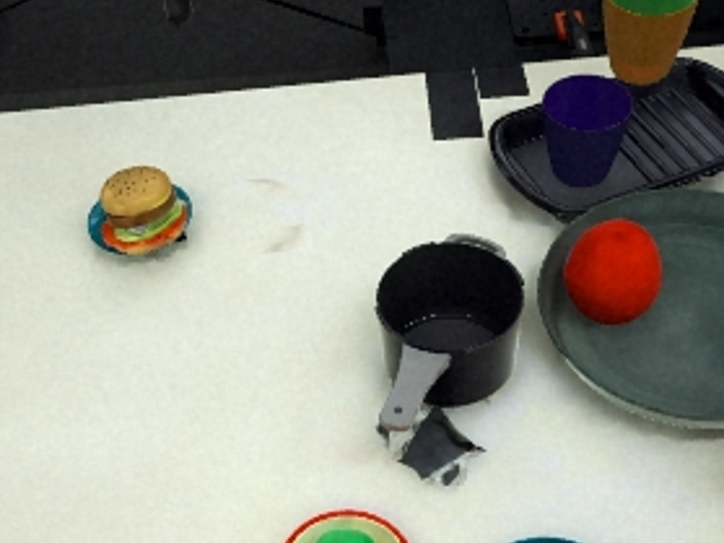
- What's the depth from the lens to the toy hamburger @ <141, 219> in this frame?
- around 42.4 inches
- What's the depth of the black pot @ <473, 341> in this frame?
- around 40.6 inches
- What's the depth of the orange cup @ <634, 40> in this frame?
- around 41.0 inches
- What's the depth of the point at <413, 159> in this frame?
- around 46.9 inches
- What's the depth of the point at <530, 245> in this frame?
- around 43.5 inches
